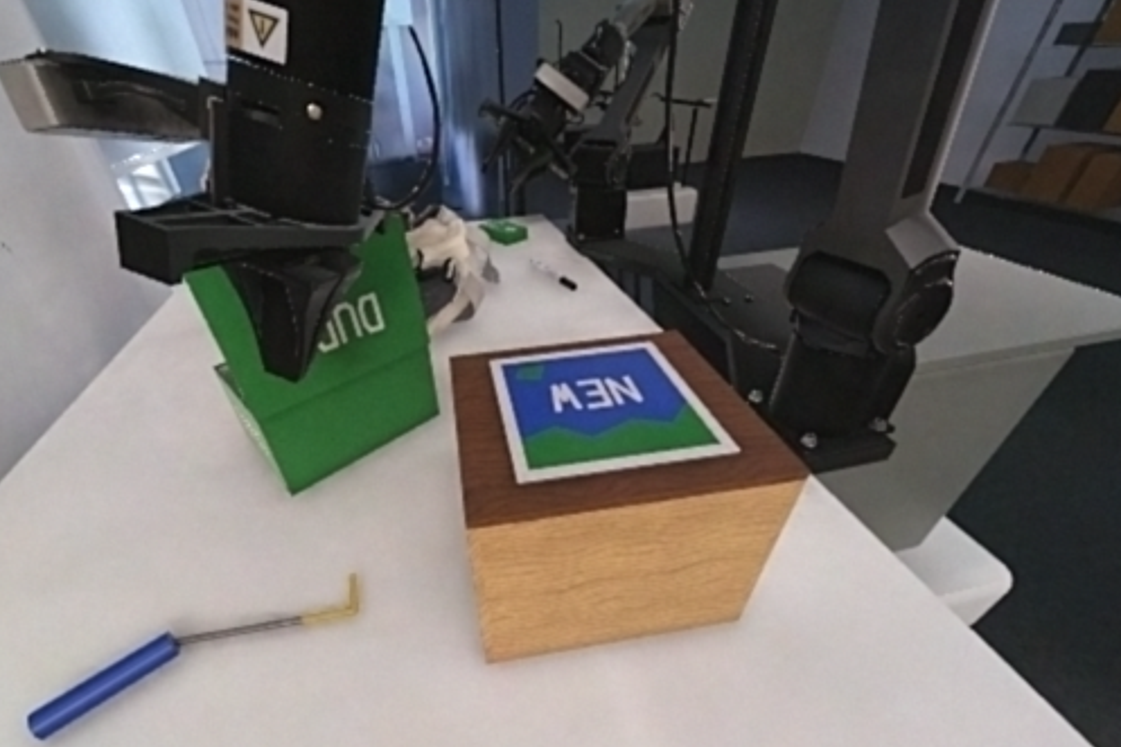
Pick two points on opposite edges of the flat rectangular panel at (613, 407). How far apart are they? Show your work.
True size ≈ 11.4 cm
Endpoints: (503, 423), (694, 396)
Size in the image = √((694 - 503)² + (423 - 396)²) = 193 px
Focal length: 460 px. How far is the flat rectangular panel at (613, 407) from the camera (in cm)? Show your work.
Distance = focal length × true size / size in the image = 460 × 11.4 / 193 = 27.2 cm
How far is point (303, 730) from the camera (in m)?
0.271
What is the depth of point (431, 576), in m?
0.348
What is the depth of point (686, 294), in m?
0.671
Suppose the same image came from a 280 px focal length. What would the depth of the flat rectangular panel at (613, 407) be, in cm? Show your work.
Distance = focal length × true size / size in the image = 280 × 11.4 / 193 = 16.5 cm
